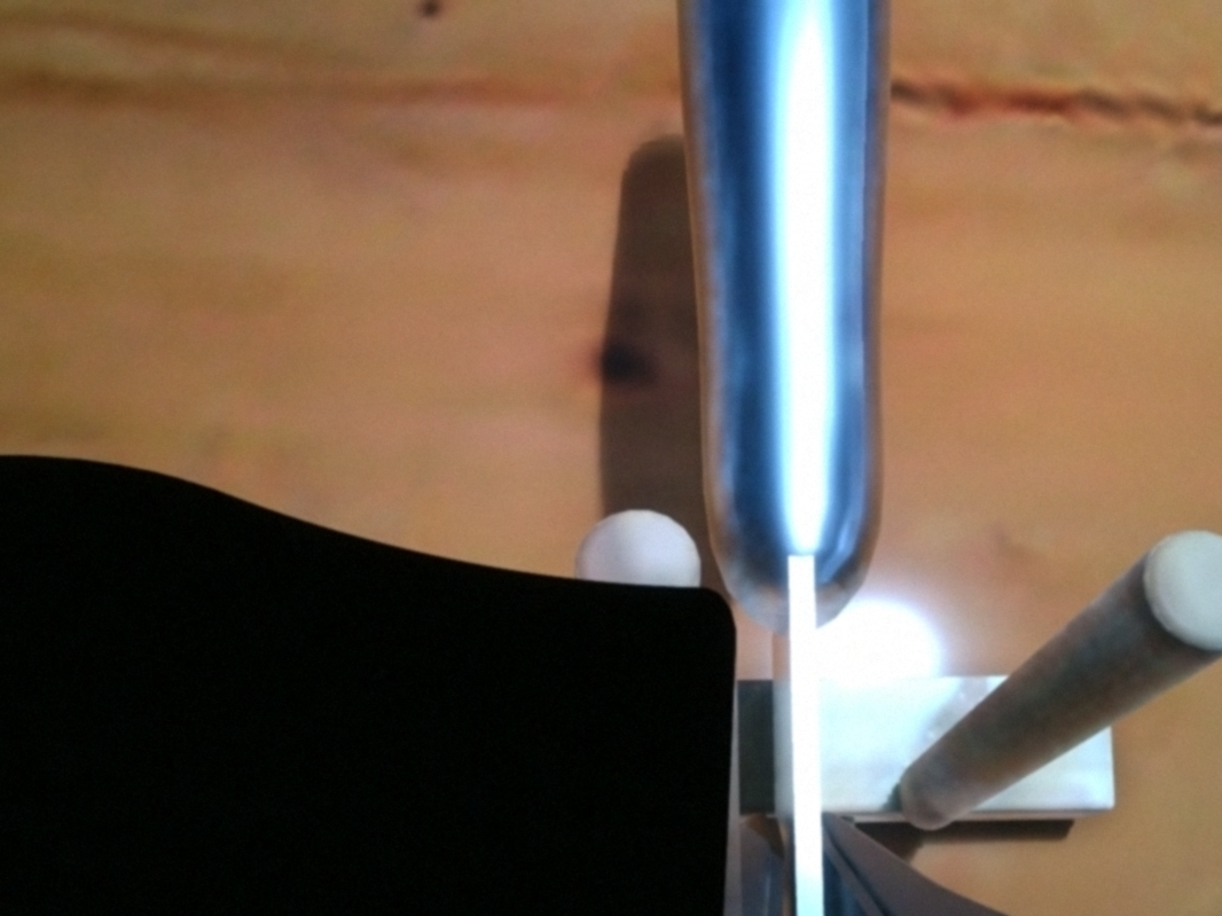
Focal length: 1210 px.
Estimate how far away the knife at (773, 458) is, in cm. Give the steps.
Real size: about 1.6 cm
Edges: (702, 458), (884, 458)
Size in pixels = 884 - 702 = 182 px
Distance from the camera = focal length * real size / size in pixels = 1210 * 1.6 / 182 = 10.6 cm
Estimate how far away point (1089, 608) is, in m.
0.103
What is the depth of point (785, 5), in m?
0.114
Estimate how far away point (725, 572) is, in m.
0.109
